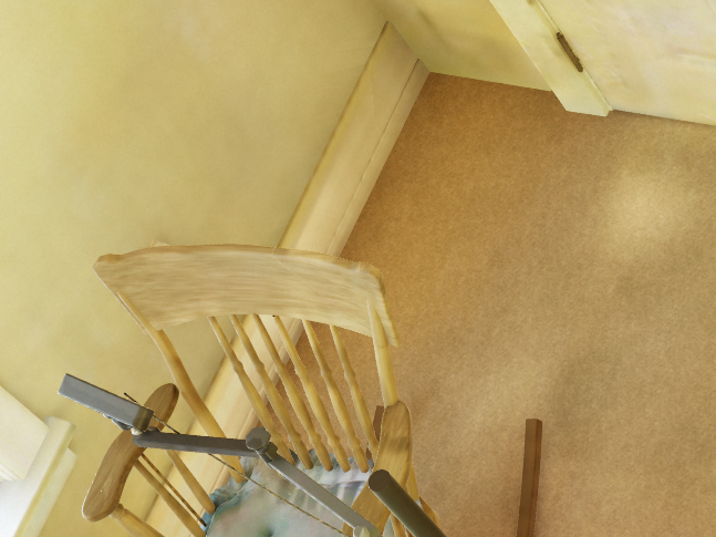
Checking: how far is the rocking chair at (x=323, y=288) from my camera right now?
4.22 m

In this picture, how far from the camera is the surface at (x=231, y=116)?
5.04 m

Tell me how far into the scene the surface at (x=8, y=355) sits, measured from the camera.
4.65 m

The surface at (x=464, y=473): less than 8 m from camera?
yes

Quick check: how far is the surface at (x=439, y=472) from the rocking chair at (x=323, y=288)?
0.89 m

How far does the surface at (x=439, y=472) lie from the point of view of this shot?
5.01 m

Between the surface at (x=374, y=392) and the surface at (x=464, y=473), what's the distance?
0.28 m

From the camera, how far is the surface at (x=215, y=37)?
4.96 m

